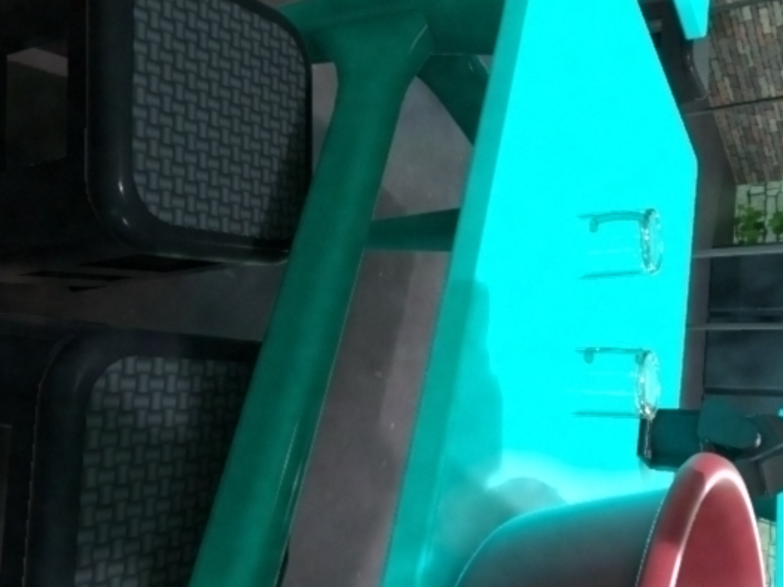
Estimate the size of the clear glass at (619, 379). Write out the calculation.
Real size ≈ 9.3 cm
Edge pixels: (559, 378), (660, 381)
Size in pixels = √((660 - 559)² + (381 - 378)²) = 101 px
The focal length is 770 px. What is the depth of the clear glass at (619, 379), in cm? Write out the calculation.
Depth = focal length × real size / size in pixels = 770 × 9.3 / 101 = 70.9 cm
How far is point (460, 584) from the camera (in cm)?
50.2
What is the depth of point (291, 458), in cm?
64.0
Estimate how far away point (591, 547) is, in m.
0.463
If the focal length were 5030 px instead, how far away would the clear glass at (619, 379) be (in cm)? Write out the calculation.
Depth = focal length × real size / size in pixels = 5030 × 9.3 / 101 = 463.2 cm
